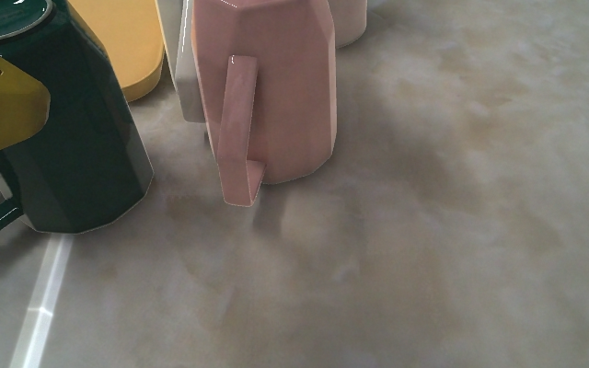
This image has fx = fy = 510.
- depth from camera for the surface at column 59, row 179
No need to be exact.
- 10 in.
- Given the pink mug at pixel column 251, row 142 and the surface at column 558, row 344, return the one farther from the camera.
- The pink mug at pixel column 251, row 142.
- I want to know how far the surface at column 501, row 225 is from the camera. No need to be exact.
- 11 in.
- how far past the surface at column 287, row 327 is the surface at column 340, row 136, depth-wise
No need to be exact.
- 4 in.
- dist the pink mug at pixel column 251, row 142 to the surface at column 501, row 225? No need to be exact.
- 6 in.
- How far into the scene is the surface at column 51, row 183, counting from the camera? No need to be exact.
- 10 in.
- Please give distance of the surface at column 59, row 179 from the surface at column 340, row 136. No need to be exact.
- 7 in.
- the depth at the surface at column 68, row 316? No need to be exact.
- 10 in.
